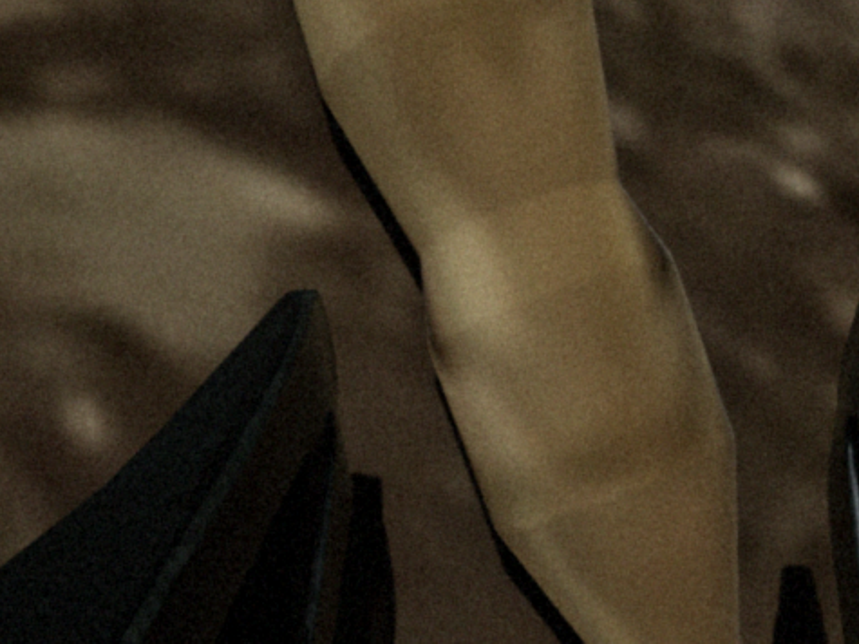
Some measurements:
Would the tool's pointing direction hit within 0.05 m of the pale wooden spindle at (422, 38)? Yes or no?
Yes.
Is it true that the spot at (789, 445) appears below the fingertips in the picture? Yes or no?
Yes.
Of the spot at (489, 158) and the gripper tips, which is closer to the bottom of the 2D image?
The gripper tips.
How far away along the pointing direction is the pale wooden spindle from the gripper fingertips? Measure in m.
0.036
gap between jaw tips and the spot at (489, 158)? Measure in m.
0.029
